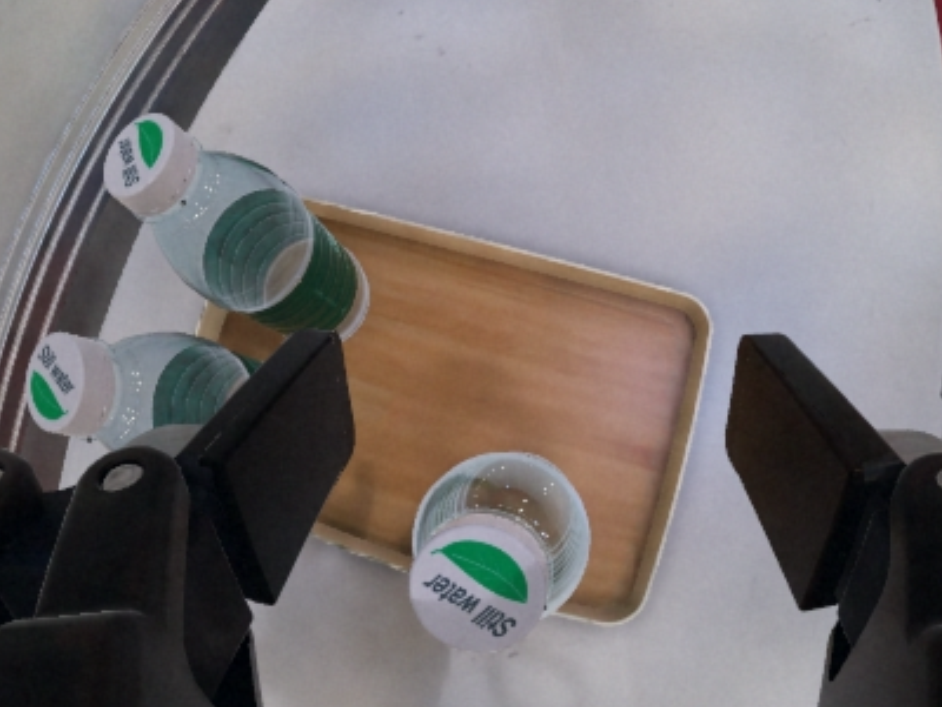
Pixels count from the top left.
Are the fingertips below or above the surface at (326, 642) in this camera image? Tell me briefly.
In the camera image, the fingertips are above the surface at (326, 642).
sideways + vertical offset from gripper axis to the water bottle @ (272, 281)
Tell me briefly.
It's 11.1 cm to the left and 2.0 cm down.
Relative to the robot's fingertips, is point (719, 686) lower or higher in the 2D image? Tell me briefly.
In the 2D image, point (719, 686) appears lower than the robot's fingertips.
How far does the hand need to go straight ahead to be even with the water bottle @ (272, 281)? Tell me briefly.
11.7 cm more.
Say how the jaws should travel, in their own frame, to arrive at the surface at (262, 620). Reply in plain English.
17.6 cm to the left, 23.8 cm down and 11.3 cm forward in the hand's frame.
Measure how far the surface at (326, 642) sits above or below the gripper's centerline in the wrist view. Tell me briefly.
It's 24.3 cm down.
